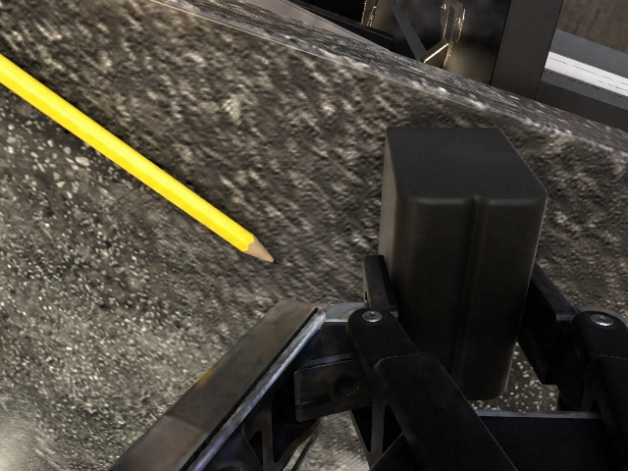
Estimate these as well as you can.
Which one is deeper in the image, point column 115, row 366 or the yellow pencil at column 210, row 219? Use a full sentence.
Looking at the yellow pencil at column 210, row 219 and point column 115, row 366, the one further back is point column 115, row 366.

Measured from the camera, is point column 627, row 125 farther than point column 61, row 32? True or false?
True

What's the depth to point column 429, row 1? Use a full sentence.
Point column 429, row 1 appears at a camera distance of 0.370 meters.

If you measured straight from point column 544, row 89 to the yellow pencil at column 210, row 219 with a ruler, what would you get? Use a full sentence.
distance from point column 544, row 89 to the yellow pencil at column 210, row 219 is roughly 0.258 meters

